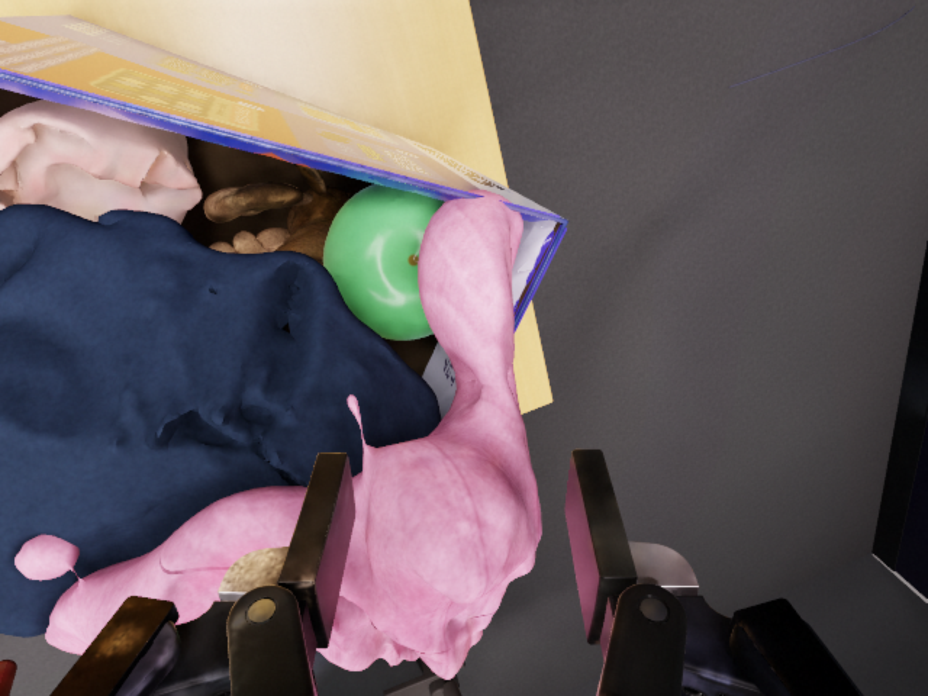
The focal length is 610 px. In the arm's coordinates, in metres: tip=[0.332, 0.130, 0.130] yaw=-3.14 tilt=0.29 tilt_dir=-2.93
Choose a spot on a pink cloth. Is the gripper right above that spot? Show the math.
Pink cloth: at (456, 502)
Spot straight below the gripper: (374, 273)
Error right in the image: about 0.005 m
Error up in the image: about -0.030 m
Image right, in the arm's axes = (cos(yaw), sin(yaw)) = (cos(-3.14), sin(-3.14)) = (-1.000, -0.002)
Image up, in the arm's axes = (-sin(yaw), cos(yaw)) = (0.002, -1.000)
Move = error right * image right + error up * image up = 0.005 * (-1.000, -0.002) + (-0.030) * (0.002, -1.000) = (-0.005, 0.030) m
Goal = tip + move = (0.332, 0.130) + (-0.005, 0.030) = (0.327, 0.160) m
Distance to move = sqrt((-0.005)^2 + 0.030^2) = 0.030 m
Lined up (within 0.02 m)? 0.030 >= 0.02, so no
